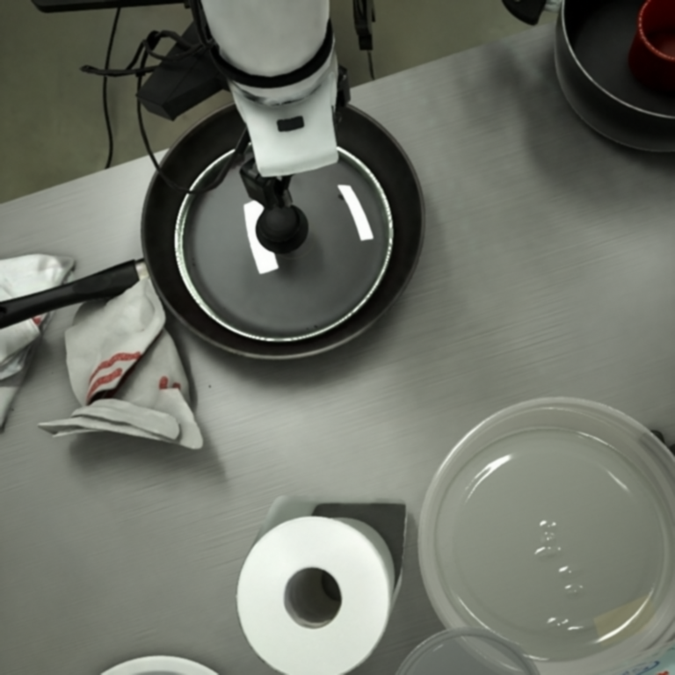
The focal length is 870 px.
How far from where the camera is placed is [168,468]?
0.945 m

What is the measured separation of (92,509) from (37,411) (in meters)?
0.129

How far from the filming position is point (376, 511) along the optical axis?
0.915 m

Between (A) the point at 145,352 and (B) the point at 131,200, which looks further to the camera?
(B) the point at 131,200

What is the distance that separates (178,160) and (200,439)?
32.4 cm

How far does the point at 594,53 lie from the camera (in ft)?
3.343

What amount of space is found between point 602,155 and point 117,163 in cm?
139.2

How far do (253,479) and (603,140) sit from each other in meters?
0.549

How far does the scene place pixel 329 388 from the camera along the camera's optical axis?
95.2 cm

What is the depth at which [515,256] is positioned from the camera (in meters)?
0.970

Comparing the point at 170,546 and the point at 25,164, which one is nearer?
the point at 170,546

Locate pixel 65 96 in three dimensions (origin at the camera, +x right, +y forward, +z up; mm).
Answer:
(-671, 2146, 595)

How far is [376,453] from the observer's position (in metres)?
0.930

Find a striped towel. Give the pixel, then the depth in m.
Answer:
(112, 388), 0.913 m

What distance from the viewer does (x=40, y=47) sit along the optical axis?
2.187 metres

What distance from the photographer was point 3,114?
2149mm

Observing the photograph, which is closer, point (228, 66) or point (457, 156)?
point (228, 66)

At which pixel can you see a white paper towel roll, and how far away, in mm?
(271, 603), 633 mm

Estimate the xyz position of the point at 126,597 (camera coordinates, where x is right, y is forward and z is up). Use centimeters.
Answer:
(-22.2, 91.6, -27.3)
